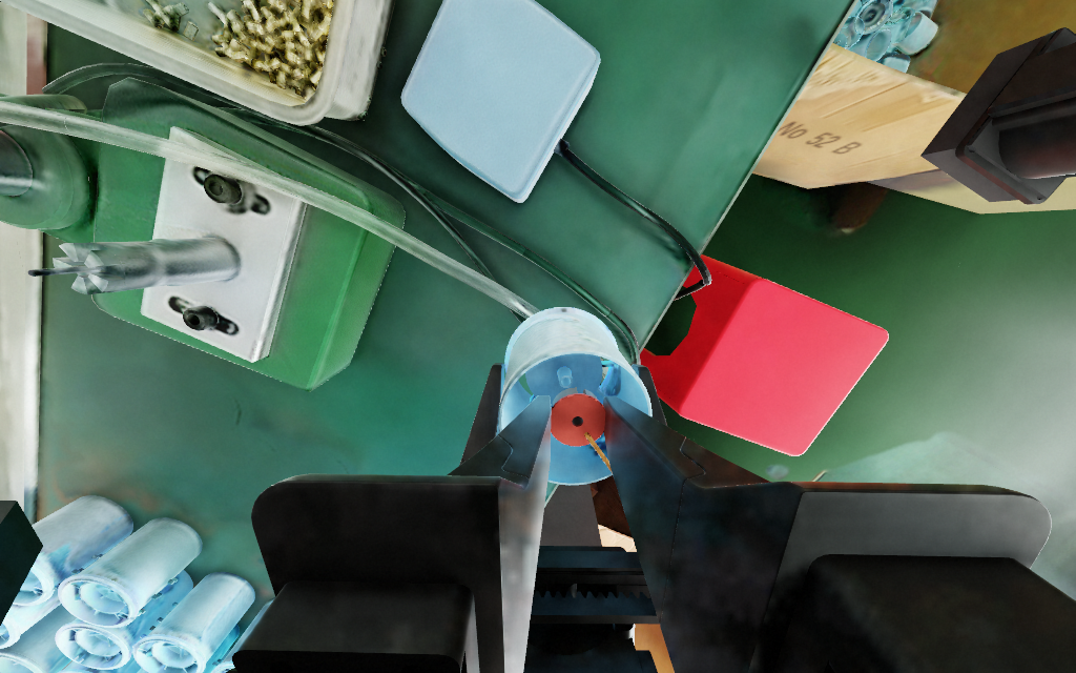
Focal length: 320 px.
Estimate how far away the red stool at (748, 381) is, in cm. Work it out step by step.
True size ~ 25.5 cm
Endpoints: (727, 433), (788, 288)
Size in pixels = sqrt((788 - 727)**2 + (433 - 288)**2) = 157 px
Depth = focal length * true size / size in pixels = 320 * 25.5 / 157 = 52.0 cm
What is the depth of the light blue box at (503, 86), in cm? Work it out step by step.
True size ~ 8.3 cm
Endpoints: (428, 32), (565, 131)
Size in pixels = sqrt((565 - 428)**2 + (131 - 32)**2) = 169 px
Depth = focal length * true size / size in pixels = 320 * 8.3 / 169 = 15.7 cm
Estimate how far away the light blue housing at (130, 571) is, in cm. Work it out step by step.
True size ~ 5.1 cm
Endpoints: (114, 547), (150, 599)
Size in pixels = sqrt((150 - 114)**2 + (599 - 547)**2) = 63 px
Depth = focal length * true size / size in pixels = 320 * 5.1 / 63 = 25.9 cm
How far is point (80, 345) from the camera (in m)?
0.240
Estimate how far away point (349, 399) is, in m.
0.253
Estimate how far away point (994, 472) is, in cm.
113.8
